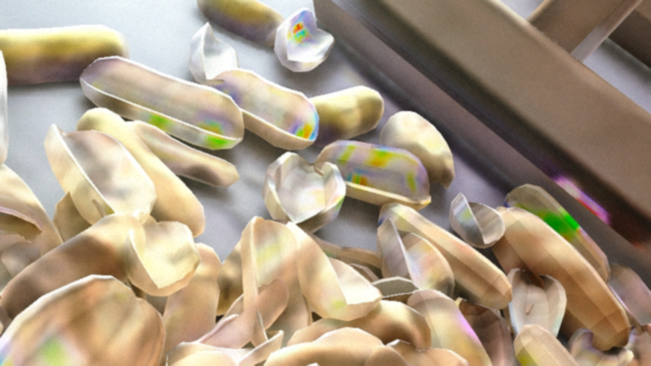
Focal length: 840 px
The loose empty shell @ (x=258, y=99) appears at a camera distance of 23.3 centimeters.
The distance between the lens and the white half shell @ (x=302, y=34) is 28.6 centimeters.
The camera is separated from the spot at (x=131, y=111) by 20.2 centimeters.
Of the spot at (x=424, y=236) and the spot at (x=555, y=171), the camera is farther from the spot at (x=555, y=171).
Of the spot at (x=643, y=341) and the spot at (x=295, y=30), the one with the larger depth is the spot at (x=295, y=30).
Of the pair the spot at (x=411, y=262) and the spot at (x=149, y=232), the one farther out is the spot at (x=411, y=262).
